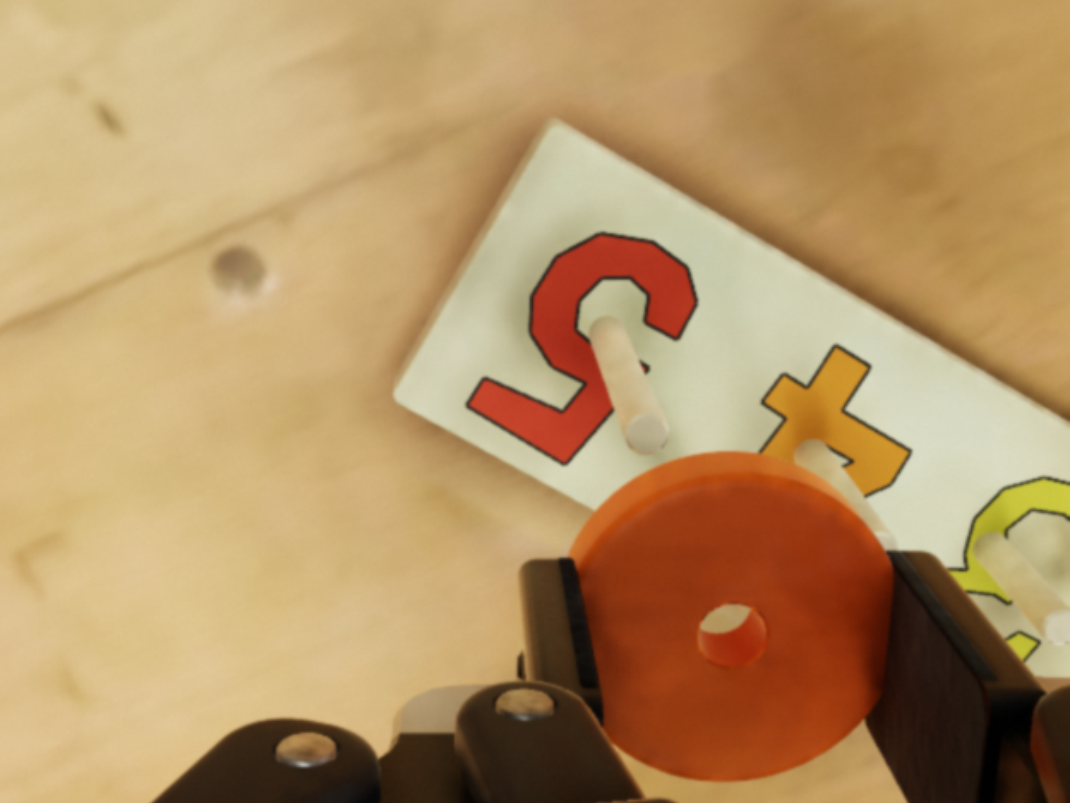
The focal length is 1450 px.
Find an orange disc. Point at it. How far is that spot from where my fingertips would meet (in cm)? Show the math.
Where the fingertips would meet: pixel (717, 627), depth ≈ 17.0 cm
Orange disc: pixel (664, 683), depth ≈ 16.3 cm
Forward = object depth - fingertip depth = 16.3 - 17.0 = -0.7 cm
Right of the fingertips ≈ -0.7 cm
Down from the fingertips ≈ 0.6 cm
Straight-line distance = √(forward² + right² + down²) = √((-0.7)² + (-0.7)² + 0.6²) = 1.2 cm
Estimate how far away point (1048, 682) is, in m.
0.14
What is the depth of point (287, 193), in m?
0.25
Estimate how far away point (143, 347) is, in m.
0.26
